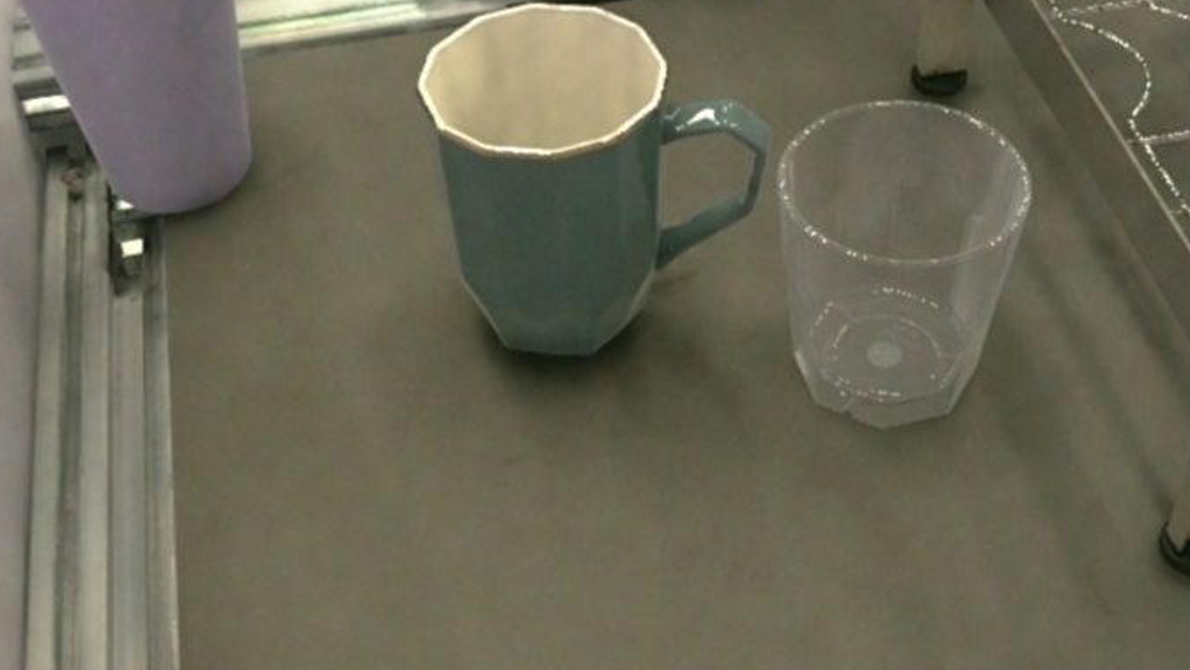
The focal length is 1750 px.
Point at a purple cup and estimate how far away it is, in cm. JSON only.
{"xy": [146, 31], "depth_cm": 65.3}
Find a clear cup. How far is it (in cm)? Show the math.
Pixel: (898, 185)
Edges: (837, 411), (929, 103)
Apparent size = sqrt((929 - 837)**2 + (411 - 103)**2) = 321 px
Actual size ~ 11.4 cm
Distance from the camera = focal length * actual size / apparent size = 1750 * 11.4 / 321 = 62.1 cm
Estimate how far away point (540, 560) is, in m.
0.600
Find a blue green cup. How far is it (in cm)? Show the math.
Pixel: (581, 128)
Edges: (455, 33), (665, 267)
Apparent size = sqrt((665 - 455)**2 + (267 - 33)**2) = 314 px
Actual size ~ 11.4 cm
Distance from the camera = focal length * actual size / apparent size = 1750 * 11.4 / 314 = 63.5 cm
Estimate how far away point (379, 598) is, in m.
0.592
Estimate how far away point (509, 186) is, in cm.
58.6
